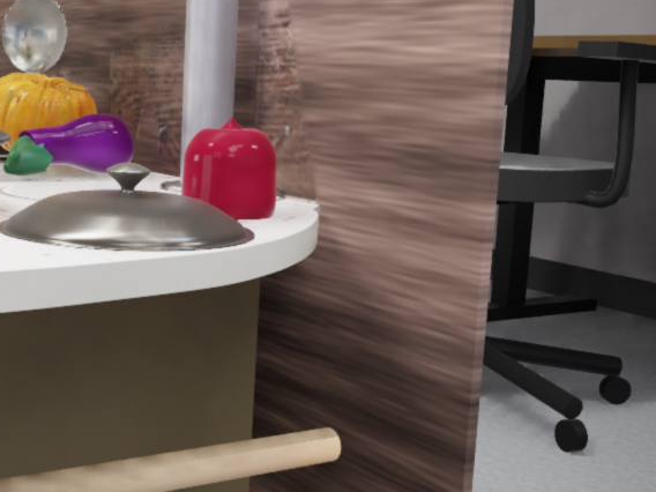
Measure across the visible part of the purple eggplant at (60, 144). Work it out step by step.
Physical size: about 6.7 cm
Opposite edges: (12, 145), (133, 143)
Size in pixels = sqrt((133 - 12)^2 + (145 - 143)^2) = 121 px
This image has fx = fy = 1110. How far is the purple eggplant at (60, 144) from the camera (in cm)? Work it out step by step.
Depth = focal length * physical size / size in pixels = 1110 * 6.7 / 121 = 61.5 cm
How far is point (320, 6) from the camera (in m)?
0.51
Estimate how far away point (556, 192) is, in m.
1.88
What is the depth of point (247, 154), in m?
0.45
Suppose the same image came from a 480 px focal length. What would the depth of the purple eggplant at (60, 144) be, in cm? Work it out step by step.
Depth = focal length * physical size / size in pixels = 480 * 6.7 / 121 = 26.6 cm
